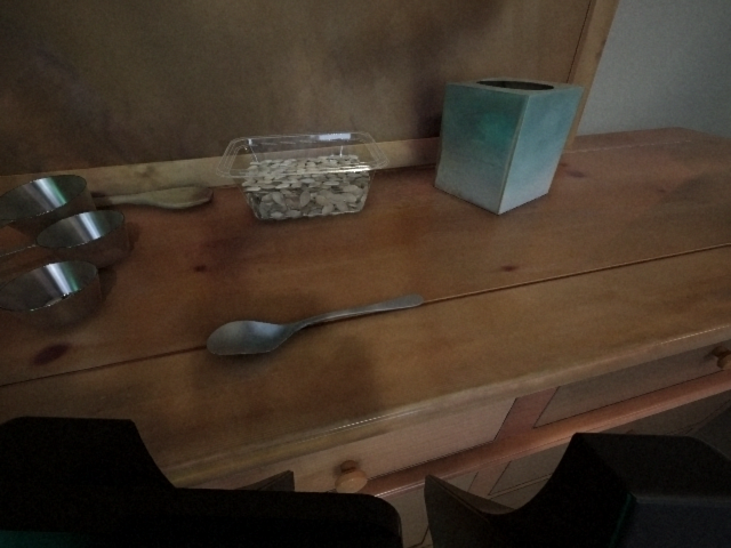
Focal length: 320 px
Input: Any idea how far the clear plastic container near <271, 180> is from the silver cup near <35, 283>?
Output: 218 mm
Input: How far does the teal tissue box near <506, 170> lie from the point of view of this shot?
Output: 361 mm
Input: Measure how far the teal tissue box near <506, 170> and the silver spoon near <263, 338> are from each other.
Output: 316 mm
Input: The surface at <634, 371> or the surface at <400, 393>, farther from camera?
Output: The surface at <634, 371>
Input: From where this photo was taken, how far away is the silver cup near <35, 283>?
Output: 260 mm
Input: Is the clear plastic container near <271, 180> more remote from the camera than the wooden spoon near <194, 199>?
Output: Nope
